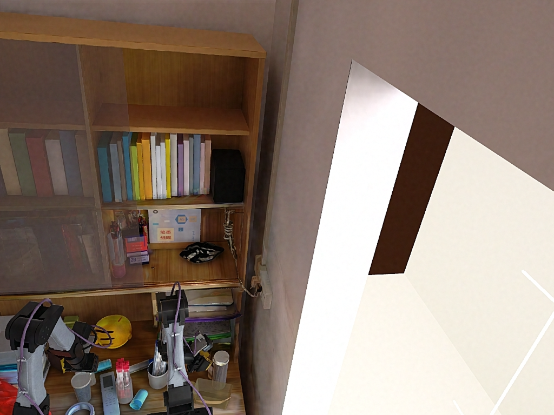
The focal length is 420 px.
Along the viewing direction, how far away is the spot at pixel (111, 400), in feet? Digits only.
5.1
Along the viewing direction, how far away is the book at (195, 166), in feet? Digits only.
4.7
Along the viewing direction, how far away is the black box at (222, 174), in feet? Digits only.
4.6
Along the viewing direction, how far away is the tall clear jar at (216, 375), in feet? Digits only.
5.3
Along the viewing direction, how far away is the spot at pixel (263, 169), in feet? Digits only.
5.1
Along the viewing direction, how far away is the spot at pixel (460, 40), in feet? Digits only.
1.6
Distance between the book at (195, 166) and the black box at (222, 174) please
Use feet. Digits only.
0.3
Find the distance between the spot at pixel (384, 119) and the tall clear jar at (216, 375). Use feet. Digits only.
4.0
